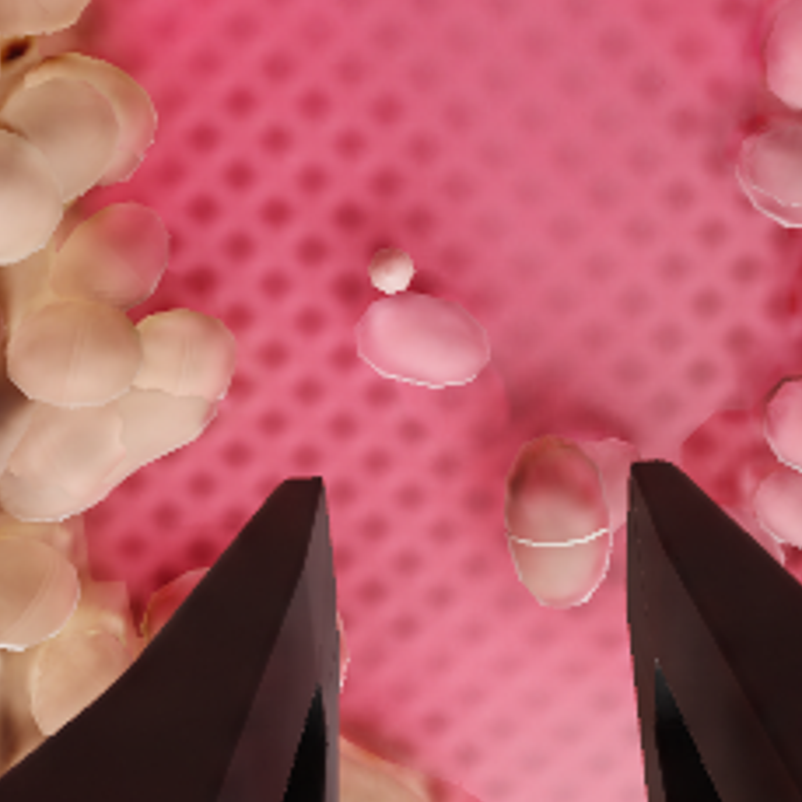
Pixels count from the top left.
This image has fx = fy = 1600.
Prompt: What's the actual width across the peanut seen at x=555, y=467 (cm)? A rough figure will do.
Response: Roughly 1 centimetre.

